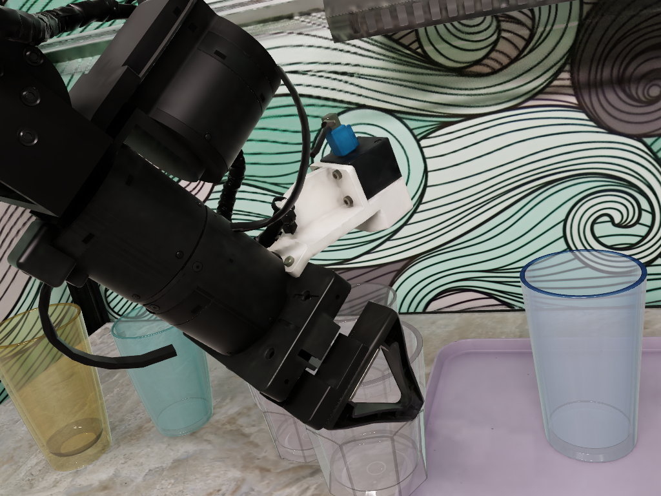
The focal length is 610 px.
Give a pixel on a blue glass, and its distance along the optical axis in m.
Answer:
(569, 348), 0.419 m

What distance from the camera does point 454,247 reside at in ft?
2.440

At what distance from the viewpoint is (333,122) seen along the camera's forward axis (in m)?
0.324

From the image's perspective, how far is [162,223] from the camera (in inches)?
10.16

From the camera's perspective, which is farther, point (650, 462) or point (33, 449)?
point (33, 449)

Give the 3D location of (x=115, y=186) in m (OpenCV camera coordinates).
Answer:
(-0.086, -0.024, 0.245)

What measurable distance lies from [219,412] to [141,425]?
0.081 metres

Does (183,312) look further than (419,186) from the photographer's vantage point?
No

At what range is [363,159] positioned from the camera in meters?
0.327

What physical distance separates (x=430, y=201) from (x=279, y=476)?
370mm

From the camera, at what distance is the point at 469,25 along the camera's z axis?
651 millimetres

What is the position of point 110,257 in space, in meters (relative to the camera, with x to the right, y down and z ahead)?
(-0.090, 0.004, 0.252)

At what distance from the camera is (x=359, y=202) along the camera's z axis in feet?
1.072

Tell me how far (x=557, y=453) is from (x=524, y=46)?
40.8 centimetres

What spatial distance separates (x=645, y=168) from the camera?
0.652 m

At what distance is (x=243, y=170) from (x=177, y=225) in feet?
0.387

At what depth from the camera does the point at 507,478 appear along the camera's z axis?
0.453 meters
